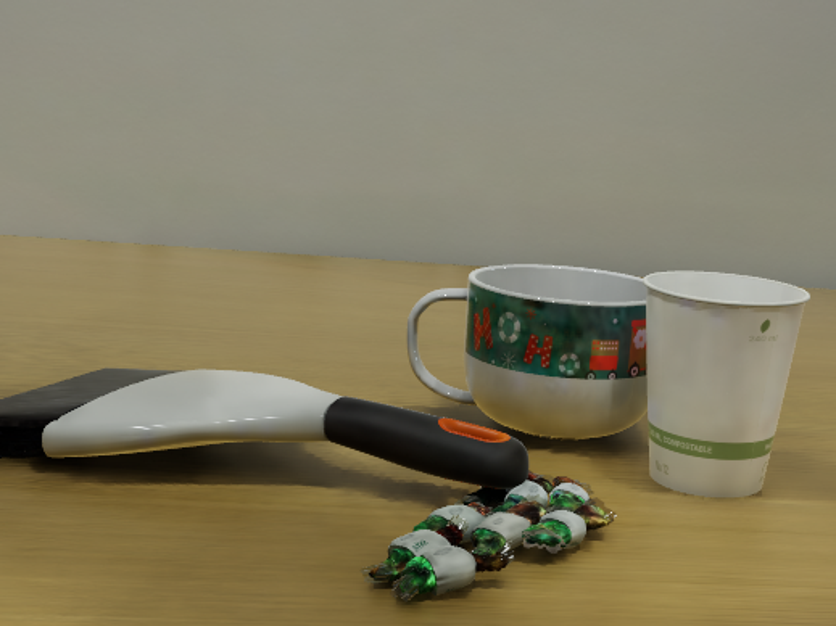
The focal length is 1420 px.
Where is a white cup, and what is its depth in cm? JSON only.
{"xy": [724, 367], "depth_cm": 72.1}
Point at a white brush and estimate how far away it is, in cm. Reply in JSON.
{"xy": [430, 443], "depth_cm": 68.4}
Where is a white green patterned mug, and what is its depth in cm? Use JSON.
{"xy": [574, 378], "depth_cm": 78.4}
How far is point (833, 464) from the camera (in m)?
0.822
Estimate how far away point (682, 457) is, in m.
0.740
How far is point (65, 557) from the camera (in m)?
0.594
